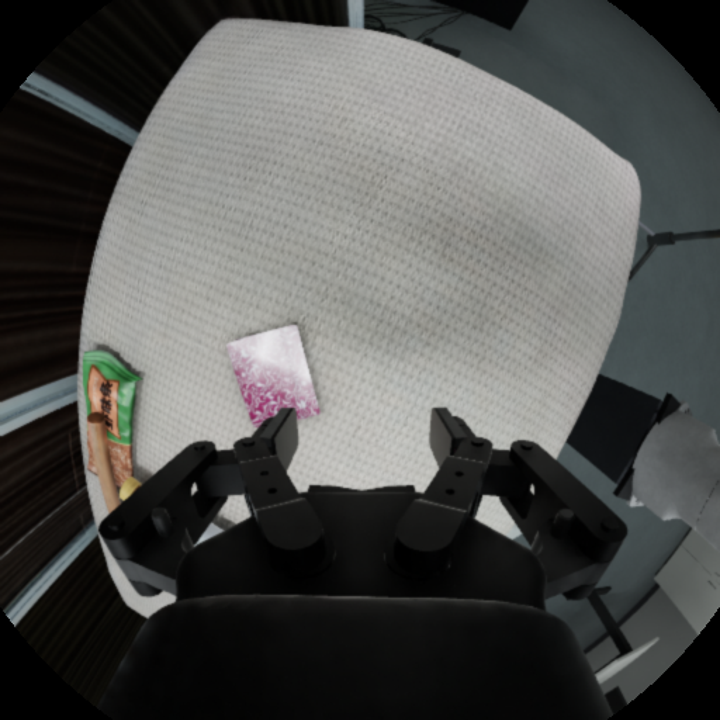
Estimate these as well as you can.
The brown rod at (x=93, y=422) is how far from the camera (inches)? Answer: Approx. 9.8 inches.
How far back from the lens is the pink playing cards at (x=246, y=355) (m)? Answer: Approx. 0.264 metres.
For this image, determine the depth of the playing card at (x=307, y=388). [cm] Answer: Approx. 27.1 centimetres.
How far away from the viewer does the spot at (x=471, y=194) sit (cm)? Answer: Approx. 23.6 centimetres.
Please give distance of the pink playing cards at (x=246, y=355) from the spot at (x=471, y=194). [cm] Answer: Approx. 25.7 centimetres.
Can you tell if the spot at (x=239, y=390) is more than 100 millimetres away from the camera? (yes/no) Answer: Yes.
